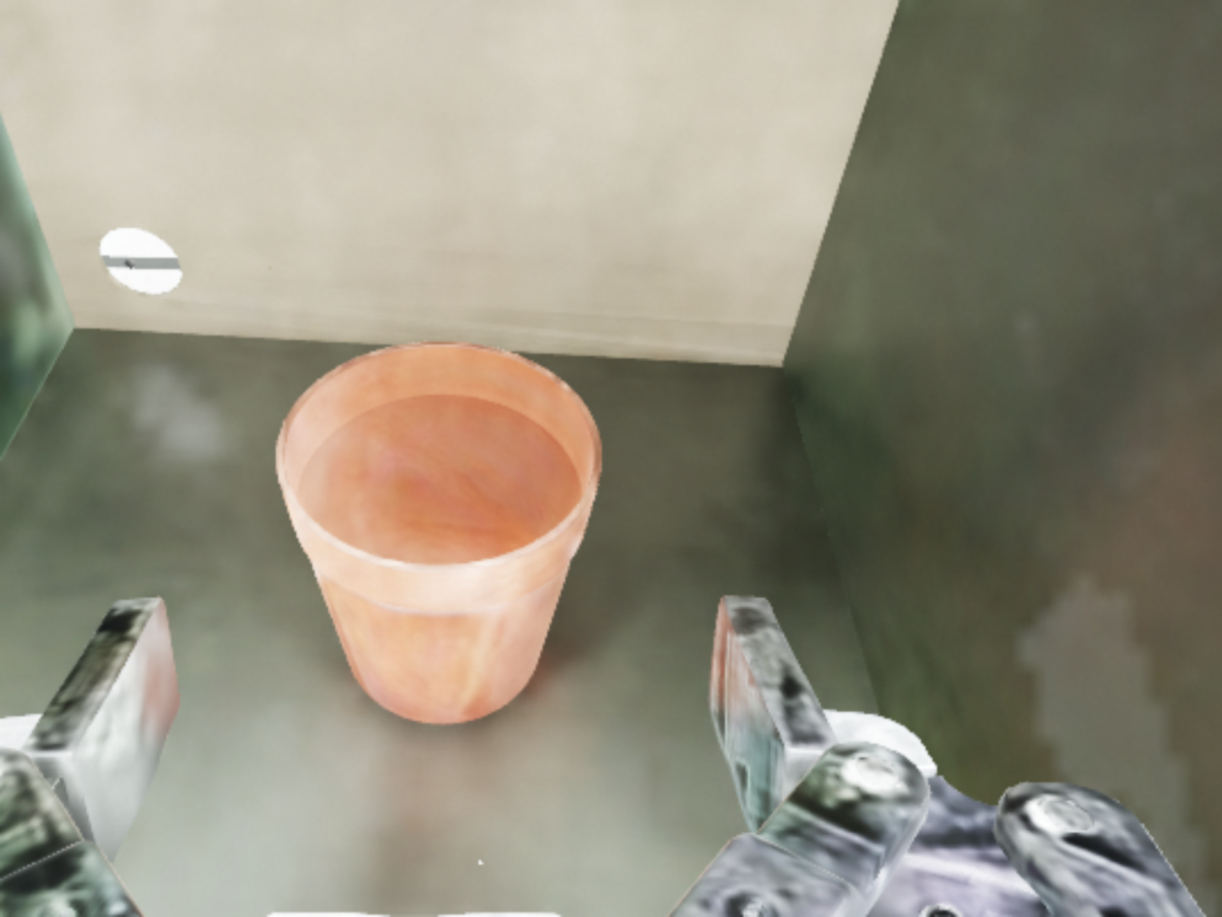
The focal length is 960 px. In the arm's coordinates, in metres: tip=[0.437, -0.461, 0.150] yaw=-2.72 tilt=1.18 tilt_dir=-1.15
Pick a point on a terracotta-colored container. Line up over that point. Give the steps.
Terracotta-colored container: pixel (466, 436)
Going straight down, the gripper lands at: (447, 850)
Gap right in the image ≈ 0.004 m
Gap up in the image ≈ 0.094 m
Image right, in the arm's axes = (cos(yaw), sin(yaw)) = (cos(-2.72), sin(-2.72)) = (-0.912, -0.409)
Image up, in the arm's axes = (-sin(yaw), cos(yaw)) = (0.409, -0.912)
Move = gap right · image right + gap up · image up = 0.004 · (-0.912, -0.409) + 0.094 · (0.409, -0.912) = (0.035, -0.087) m
Target = tip + move = (0.437, -0.461) + (0.035, -0.087) = (0.472, -0.548) m
Length of the move = √(0.035² + (-0.087)²) = 0.094 m
Lined up before the move (within 0.02 m)? 0.094 ≥ 0.02, so no
